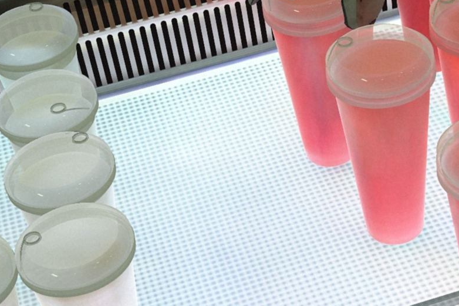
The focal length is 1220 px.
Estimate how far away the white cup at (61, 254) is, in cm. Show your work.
Actual size ≈ 9.0 cm
Opposite edges: (14, 254), (134, 254)
Size in pixels = 134 − 14 = 120 px
Distance = focal length × actual size ÷ size in pixels = 1220 × 9.0 ÷ 120 = 91.5 cm
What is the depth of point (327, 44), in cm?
109.2
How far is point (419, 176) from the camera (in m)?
1.06
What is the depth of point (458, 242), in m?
0.94
